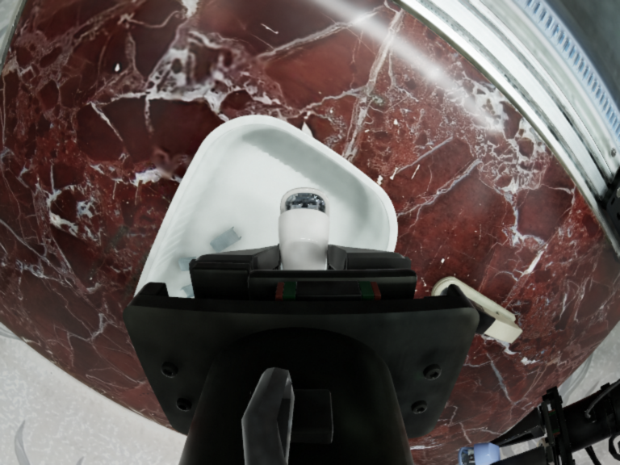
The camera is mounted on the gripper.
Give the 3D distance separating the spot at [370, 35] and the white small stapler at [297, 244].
20.0 centimeters
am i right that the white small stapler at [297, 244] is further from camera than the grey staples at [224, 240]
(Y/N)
N
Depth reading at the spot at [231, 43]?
22.3 centimeters
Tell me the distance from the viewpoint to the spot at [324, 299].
8.2 centimeters
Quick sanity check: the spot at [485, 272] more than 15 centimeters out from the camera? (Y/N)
Y
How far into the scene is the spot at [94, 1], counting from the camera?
19.0 centimeters
